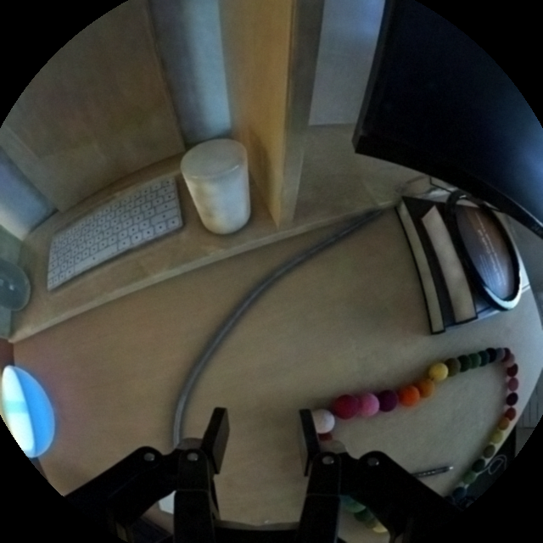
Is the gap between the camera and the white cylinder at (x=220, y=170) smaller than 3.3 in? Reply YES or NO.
NO
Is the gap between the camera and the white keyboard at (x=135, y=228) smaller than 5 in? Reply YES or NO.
NO
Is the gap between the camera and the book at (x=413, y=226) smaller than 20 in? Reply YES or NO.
YES
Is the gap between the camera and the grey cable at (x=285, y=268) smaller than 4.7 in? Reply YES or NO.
NO
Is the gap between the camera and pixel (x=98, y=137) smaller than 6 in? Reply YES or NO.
NO
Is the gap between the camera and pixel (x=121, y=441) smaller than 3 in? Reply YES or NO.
NO
